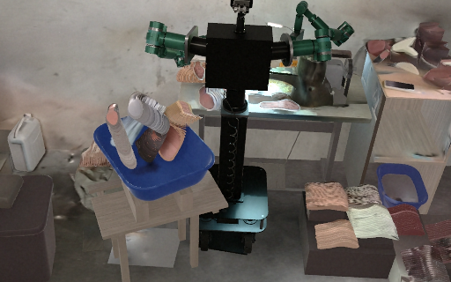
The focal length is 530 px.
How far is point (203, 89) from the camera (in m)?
3.339
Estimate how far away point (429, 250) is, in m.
3.120
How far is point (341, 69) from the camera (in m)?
3.198
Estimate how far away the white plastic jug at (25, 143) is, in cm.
399.5
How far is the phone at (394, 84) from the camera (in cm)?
310.9
